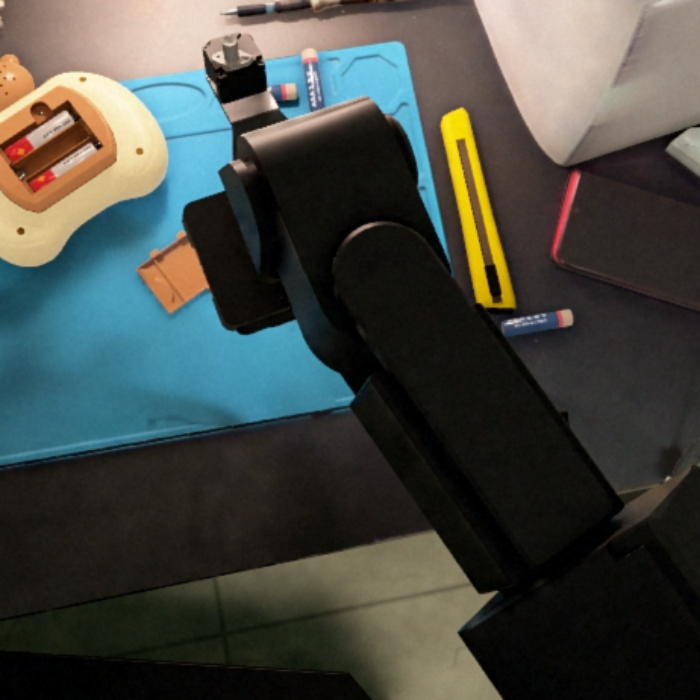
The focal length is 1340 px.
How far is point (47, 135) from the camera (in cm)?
78.8
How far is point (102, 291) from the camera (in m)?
0.810
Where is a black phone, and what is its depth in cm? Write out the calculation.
Pixel: (626, 223)
Opposite edges: (662, 298), (691, 204)
Span in the image = sqrt((691 - 662)^2 + (298 - 204)^2) = 98 px
Real span ≈ 6.5 cm
Depth = focal length * real span / span in the image = 1340 * 6.5 / 98 = 88.9 cm
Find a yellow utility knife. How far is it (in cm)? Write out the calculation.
Pixel: (468, 176)
Opposite edges: (449, 113), (499, 315)
Span in the image = sqrt((499 - 449)^2 + (315 - 113)^2) = 208 px
Real span ≈ 13.3 cm
Depth = focal length * real span / span in the image = 1340 * 13.3 / 208 = 85.7 cm
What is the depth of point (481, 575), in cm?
54.9
